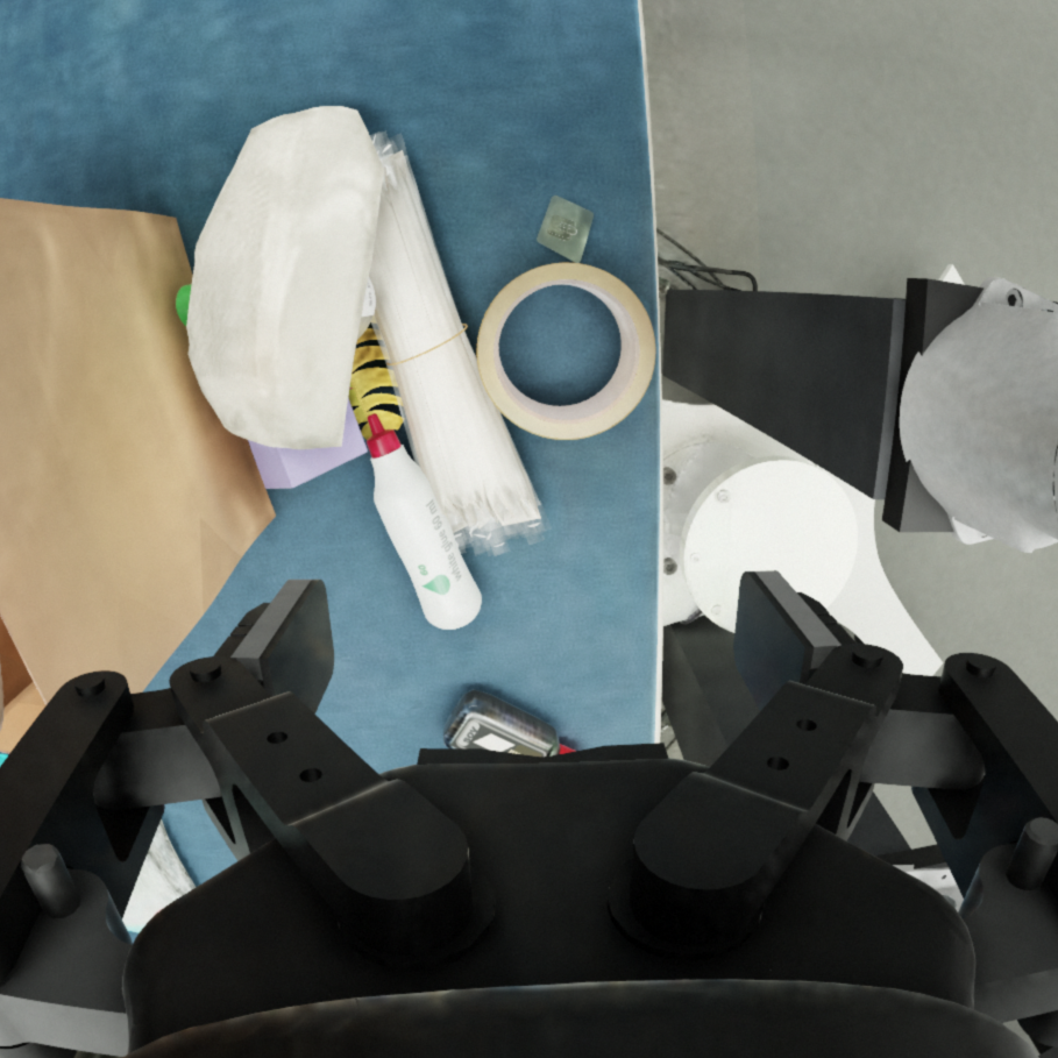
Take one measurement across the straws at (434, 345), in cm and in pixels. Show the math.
True size ≈ 4.9 cm
Opposite edges: (386, 364), (466, 334)
Apparent size = √((466 - 386)² + (364 - 334)²) = 85 px
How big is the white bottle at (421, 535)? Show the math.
True size ≈ 11.4 cm
Opposite edges: (386, 455), (462, 625)
Apparent size = √((462 - 386)² + (625 - 455)²) = 186 px
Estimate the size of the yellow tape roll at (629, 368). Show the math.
True size ≈ 9.6 cm
Opposite edges: (477, 351), (655, 351)
Apparent size = 655 - 477 = 178 px
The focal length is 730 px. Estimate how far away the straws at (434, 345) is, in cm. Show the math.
Depth = focal length × true size / apparent size = 730 × 4.9 / 85 = 42.1 cm
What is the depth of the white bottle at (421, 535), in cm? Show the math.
Depth = focal length × true size / apparent size = 730 × 11.4 / 186 = 44.7 cm
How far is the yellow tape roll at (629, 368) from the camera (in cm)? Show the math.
Depth = focal length × true size / apparent size = 730 × 9.6 / 178 = 39.4 cm
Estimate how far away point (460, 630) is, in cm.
48.8
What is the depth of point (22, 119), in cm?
35.8
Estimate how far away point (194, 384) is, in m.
0.390
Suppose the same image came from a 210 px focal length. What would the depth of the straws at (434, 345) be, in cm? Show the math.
Depth = focal length × true size / apparent size = 210 × 4.9 / 85 = 12.1 cm
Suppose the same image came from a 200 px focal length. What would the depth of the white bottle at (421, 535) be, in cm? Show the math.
Depth = focal length × true size / apparent size = 200 × 11.4 / 186 = 12.3 cm
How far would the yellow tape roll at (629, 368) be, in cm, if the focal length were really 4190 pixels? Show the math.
Depth = focal length × true size / apparent size = 4190 × 9.6 / 178 = 226.0 cm
